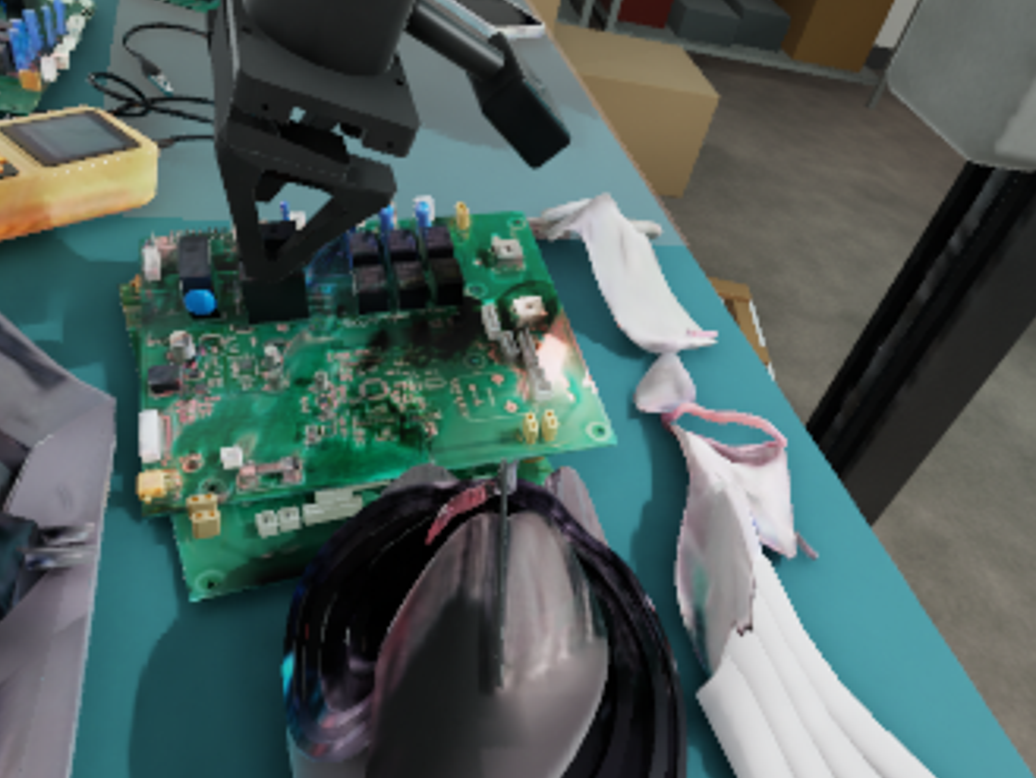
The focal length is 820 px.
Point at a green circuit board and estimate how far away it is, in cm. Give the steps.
Position in the image: (370, 401)
Endpoints: (141, 376), (563, 310)
Span in pixels = sqrt((563 - 141)^2 + (376 - 310)^2) = 427 px
Actual span: about 20.2 cm
Depth = focal length * actual span / span in pixels = 820 * 20.2 / 427 = 38.8 cm
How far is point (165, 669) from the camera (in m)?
0.29
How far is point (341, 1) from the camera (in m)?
0.28
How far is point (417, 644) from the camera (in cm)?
24.5
